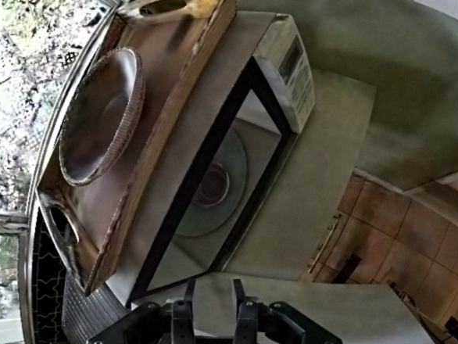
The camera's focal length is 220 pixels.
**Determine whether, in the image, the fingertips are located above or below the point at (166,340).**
above

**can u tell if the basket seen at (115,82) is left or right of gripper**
left

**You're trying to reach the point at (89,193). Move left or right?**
left

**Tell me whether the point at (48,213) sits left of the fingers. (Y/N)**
Y

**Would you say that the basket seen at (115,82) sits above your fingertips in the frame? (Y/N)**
Y

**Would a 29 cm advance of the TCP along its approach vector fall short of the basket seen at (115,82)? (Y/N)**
N

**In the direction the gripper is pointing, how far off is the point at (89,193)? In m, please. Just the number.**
0.198

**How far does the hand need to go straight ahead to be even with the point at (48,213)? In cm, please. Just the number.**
18.7

